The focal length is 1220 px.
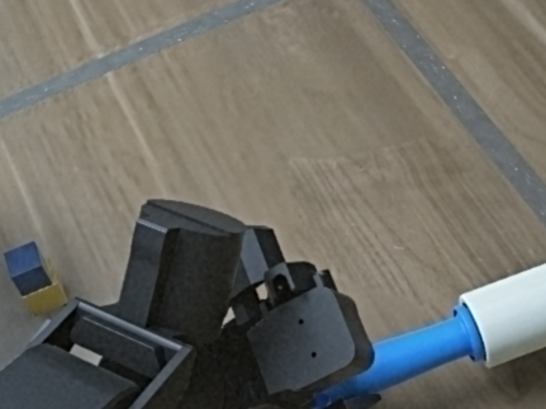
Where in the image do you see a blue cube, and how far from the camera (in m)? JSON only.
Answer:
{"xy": [18, 262], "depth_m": 0.899}

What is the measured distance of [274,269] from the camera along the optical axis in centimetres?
67.9

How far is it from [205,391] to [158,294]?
68 millimetres

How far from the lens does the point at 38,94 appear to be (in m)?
1.08

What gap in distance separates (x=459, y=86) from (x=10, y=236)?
384 millimetres

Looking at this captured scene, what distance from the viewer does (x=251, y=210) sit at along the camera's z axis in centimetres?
95.7

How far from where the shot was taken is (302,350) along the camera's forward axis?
672 mm

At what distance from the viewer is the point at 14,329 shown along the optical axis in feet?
3.05

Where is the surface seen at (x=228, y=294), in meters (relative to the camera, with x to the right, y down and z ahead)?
(-0.023, 0.047, 0.642)

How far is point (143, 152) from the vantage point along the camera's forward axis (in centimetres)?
101.8

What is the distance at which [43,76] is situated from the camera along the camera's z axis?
1.10 m

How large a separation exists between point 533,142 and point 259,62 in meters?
0.25

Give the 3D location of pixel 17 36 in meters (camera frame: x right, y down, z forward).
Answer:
(-0.238, -0.157, 1.141)

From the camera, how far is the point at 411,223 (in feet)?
3.02
